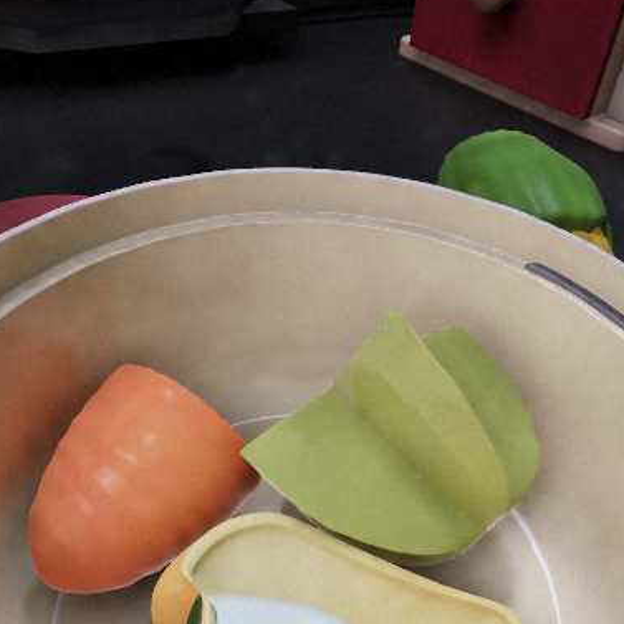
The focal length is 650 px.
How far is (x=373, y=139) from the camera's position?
0.915ft

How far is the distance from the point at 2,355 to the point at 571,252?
0.314 feet

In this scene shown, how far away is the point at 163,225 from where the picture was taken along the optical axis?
122 mm

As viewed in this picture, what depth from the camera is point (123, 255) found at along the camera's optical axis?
117mm

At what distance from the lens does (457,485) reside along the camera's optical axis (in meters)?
0.100

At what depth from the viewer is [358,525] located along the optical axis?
97mm

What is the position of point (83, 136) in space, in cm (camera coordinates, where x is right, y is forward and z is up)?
(-8.7, 26.1, 6.7)

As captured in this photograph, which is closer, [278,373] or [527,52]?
[278,373]

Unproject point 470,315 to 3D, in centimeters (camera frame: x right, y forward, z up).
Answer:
(3.3, 13.1, -0.1)

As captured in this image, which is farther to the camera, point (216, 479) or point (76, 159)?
point (76, 159)

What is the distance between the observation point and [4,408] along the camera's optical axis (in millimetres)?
105

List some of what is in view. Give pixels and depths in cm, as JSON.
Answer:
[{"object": "green leafy food", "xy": [393, 427], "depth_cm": 10.3}]

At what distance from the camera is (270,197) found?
0.419ft

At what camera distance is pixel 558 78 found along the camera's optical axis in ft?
0.950

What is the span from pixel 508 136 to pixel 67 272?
0.406 feet

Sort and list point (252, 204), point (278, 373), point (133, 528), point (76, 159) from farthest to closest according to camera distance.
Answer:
point (76, 159)
point (278, 373)
point (252, 204)
point (133, 528)

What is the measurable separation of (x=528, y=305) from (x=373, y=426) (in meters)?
0.041

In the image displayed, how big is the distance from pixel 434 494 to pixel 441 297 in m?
0.045
